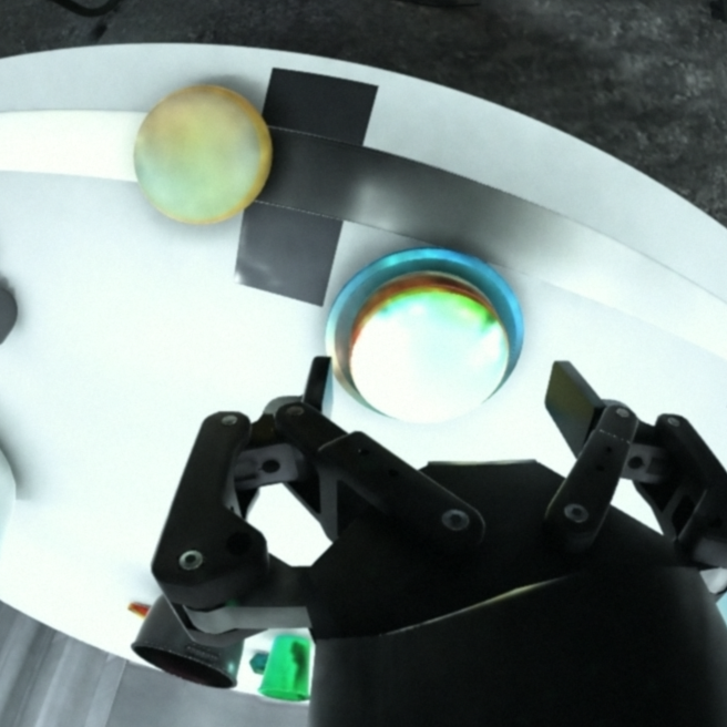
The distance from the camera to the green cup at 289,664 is 38 cm.
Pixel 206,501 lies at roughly 8 cm from the camera.
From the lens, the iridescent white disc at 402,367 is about 18 cm away.
